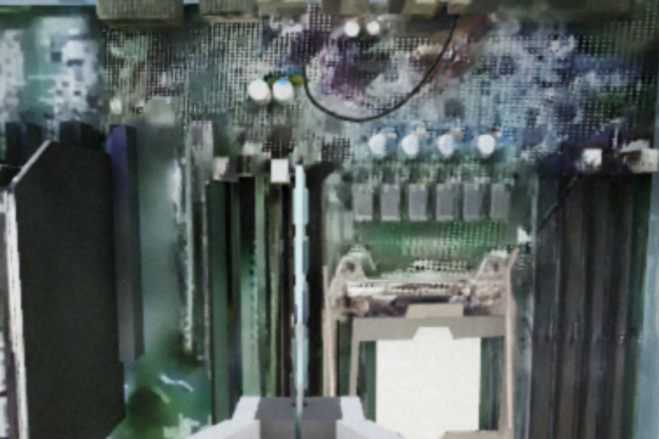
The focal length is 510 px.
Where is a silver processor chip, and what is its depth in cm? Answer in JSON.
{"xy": [422, 389], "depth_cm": 19.8}
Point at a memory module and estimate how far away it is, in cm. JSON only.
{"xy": [298, 202], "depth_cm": 11.9}
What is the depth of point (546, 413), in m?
0.201
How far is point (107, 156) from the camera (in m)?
0.187
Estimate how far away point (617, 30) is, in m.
0.194
